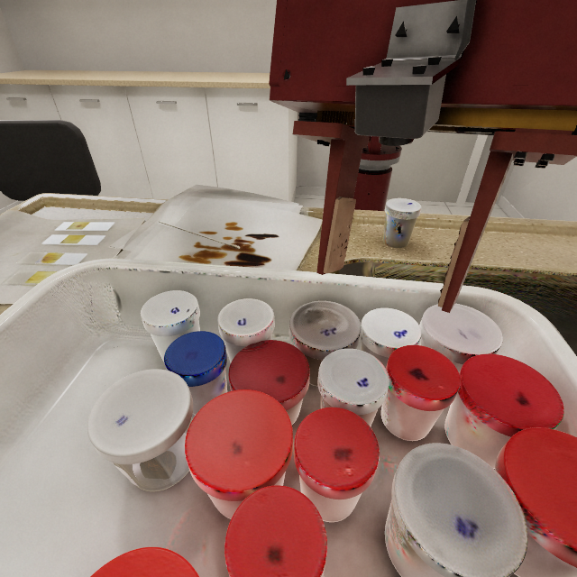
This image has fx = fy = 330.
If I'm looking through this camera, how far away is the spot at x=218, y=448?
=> 168 millimeters
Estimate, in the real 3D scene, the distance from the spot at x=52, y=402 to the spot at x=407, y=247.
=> 405 millimeters
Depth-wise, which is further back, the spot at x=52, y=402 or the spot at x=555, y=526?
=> the spot at x=52, y=402
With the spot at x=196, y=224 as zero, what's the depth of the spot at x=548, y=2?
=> -375 millimeters
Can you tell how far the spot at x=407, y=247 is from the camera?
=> 437 millimeters
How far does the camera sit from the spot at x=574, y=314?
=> 424 millimeters
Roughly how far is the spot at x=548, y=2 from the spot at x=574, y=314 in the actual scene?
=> 444 millimeters
